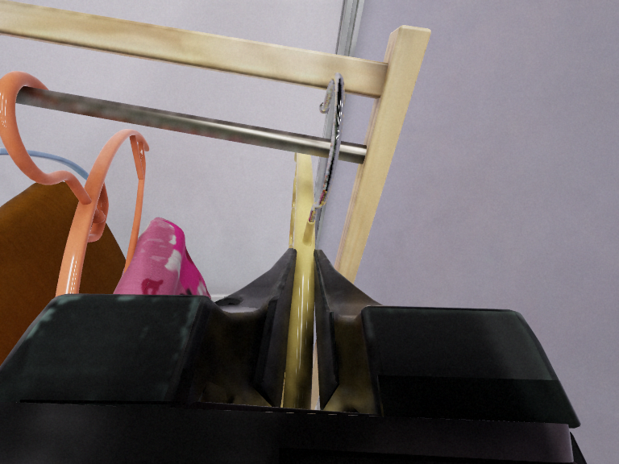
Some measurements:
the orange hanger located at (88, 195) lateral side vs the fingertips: Left
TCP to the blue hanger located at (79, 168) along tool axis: 21.7 cm
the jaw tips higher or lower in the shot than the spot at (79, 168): Lower
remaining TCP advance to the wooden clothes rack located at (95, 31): 5.8 cm
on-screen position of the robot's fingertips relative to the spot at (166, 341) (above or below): Above
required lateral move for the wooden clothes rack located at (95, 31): Left
